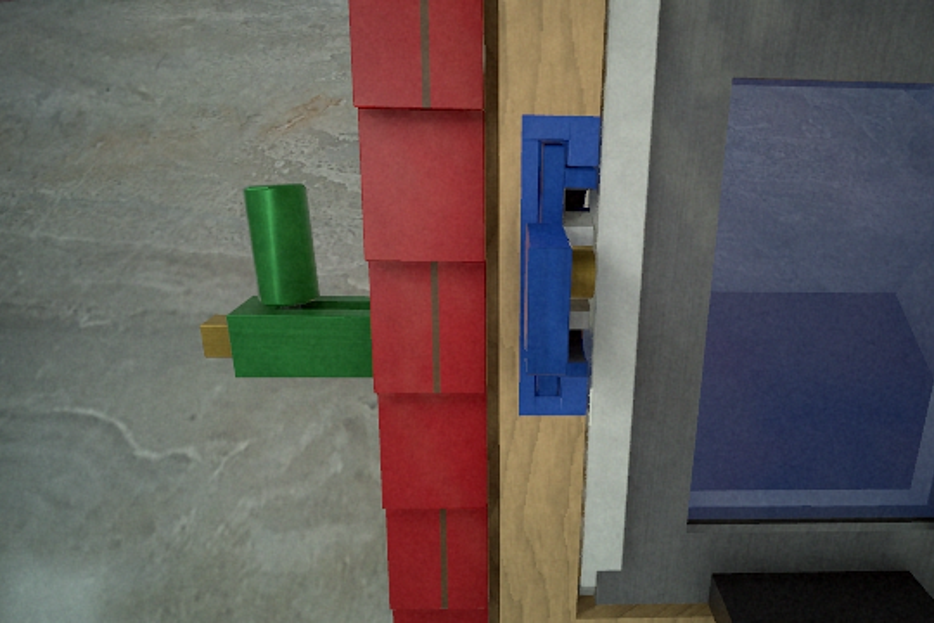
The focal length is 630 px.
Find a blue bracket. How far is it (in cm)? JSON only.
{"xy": [549, 270], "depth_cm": 9.9}
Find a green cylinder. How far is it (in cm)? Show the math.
Pixel: (289, 234)
Edge pixels: (273, 183), (289, 309)
Apparent size = sqrt((289 - 273)**2 + (309 - 183)**2) = 127 px
Actual size ~ 3.1 cm
Depth = focal length * actual size / apparent size = 630 * 3.1 / 127 = 15.4 cm
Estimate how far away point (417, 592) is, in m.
0.158
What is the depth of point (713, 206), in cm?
12.1
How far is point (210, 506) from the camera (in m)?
0.244
